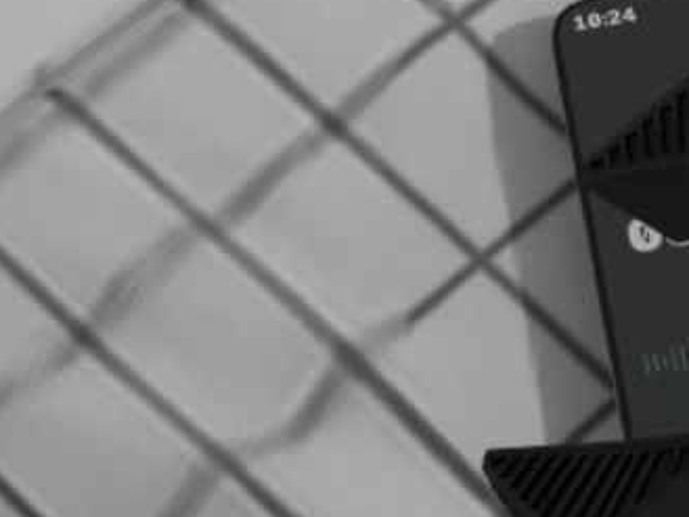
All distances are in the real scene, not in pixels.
What's the length of the vector from pixel (612, 59) to pixel (558, 15)?
Straight-line distance, pixel (612, 59) to pixel (558, 15): 1.7 centimetres.

Pixel (612, 59) is how far from the camera?
From the viewpoint of this photo, pixel (612, 59) is 120.8 centimetres away.

What's the camera's distance to pixel (675, 438)?
Pixel (675, 438) appears at a camera distance of 98.6 centimetres.

Quick one: pixel (656, 268) or pixel (635, 448), which is farther out from the camera?
Of the pair pixel (635, 448) and pixel (656, 268), the one farther out is pixel (656, 268).

